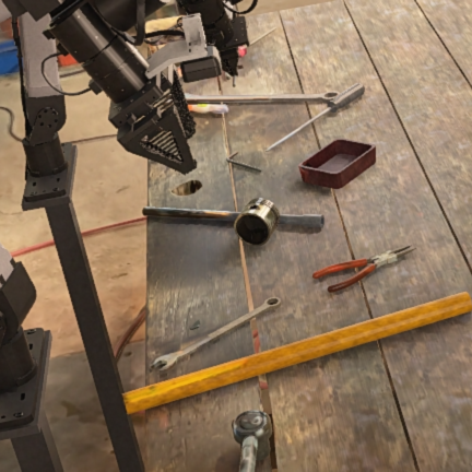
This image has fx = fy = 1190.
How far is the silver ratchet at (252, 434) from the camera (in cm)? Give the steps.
Actual span ~ 5.5 cm
Opposite edges: (249, 410), (257, 461)
Apparent span = sqrt((257 - 249)**2 + (461 - 410)**2) = 52 px
Depth = focal length * actual span / apparent span = 1190 * 5.5 / 52 = 125.9 cm
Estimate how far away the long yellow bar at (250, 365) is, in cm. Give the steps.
Actual span ~ 43.9 cm
Opposite edges: (124, 404), (470, 300)
Apparent span = sqrt((470 - 124)**2 + (404 - 300)**2) = 361 px
Depth = focal length * actual span / apparent span = 1190 * 43.9 / 361 = 144.7 cm
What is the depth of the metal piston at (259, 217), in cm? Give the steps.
Actual span ~ 7.1 cm
Opposite edges: (243, 242), (270, 201)
Apparent span = sqrt((270 - 243)**2 + (242 - 201)**2) = 49 px
Depth = focal length * actual span / apparent span = 1190 * 7.1 / 49 = 172.4 cm
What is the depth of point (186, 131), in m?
1.366
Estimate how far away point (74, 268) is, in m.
2.117
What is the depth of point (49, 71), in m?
1.946
